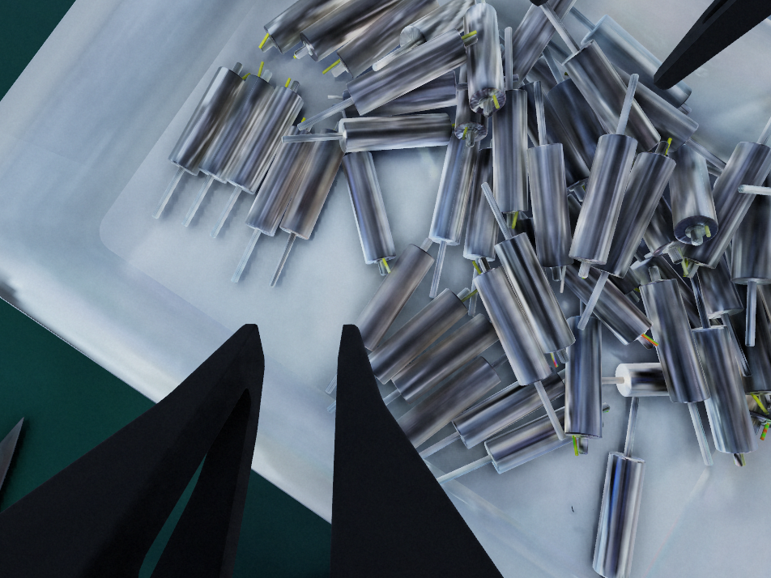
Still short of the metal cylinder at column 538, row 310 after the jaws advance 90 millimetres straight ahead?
No.
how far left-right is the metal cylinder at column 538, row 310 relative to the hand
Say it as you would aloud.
Right eighty-five millimetres.
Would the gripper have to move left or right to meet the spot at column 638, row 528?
Right.
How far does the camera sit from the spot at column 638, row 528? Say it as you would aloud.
Two hundred twenty-three millimetres.
